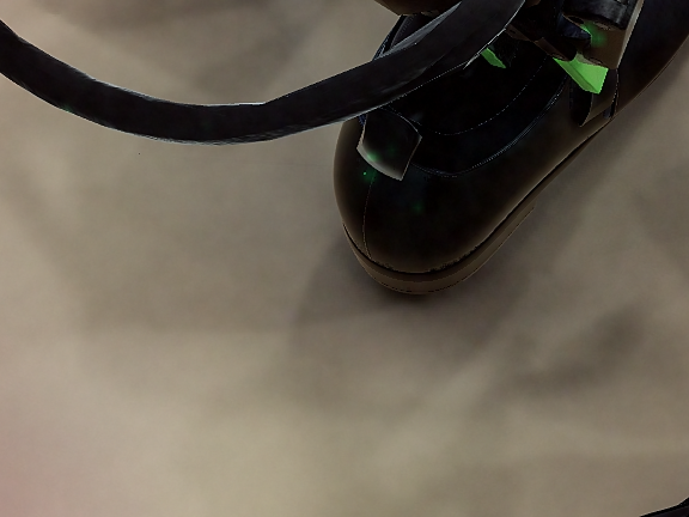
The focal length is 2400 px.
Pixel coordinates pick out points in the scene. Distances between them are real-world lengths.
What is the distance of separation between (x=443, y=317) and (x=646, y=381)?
87 mm

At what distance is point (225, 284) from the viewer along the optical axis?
1.00m

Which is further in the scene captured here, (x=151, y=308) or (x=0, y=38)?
(x=151, y=308)

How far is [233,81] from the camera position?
1049mm

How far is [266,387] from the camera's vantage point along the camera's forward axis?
976mm

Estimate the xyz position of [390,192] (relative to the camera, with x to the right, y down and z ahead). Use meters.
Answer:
(0.018, -0.026, 0.926)

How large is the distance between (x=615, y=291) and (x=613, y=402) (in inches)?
2.00

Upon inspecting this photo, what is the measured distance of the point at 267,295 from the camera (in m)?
1.00

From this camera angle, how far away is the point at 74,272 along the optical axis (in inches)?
39.68

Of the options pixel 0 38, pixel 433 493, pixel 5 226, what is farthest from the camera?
pixel 5 226

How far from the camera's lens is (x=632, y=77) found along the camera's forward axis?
1000mm

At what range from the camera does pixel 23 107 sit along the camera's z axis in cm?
105.0

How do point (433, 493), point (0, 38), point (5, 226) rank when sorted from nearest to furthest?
point (0, 38), point (433, 493), point (5, 226)

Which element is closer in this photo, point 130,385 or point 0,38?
point 0,38

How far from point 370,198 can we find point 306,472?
4.49 inches

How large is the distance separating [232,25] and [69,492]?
0.23 m

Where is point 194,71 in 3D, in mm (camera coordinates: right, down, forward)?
(-66, -82, 1053)

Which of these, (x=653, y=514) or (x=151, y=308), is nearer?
(x=653, y=514)

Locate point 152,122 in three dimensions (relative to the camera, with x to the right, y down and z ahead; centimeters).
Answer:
(-6.3, -4.5, 79.5)

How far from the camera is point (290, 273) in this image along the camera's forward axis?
100.1 cm

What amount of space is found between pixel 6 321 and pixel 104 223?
0.196ft

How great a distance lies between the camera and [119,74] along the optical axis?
3.460ft

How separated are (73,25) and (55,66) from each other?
265mm
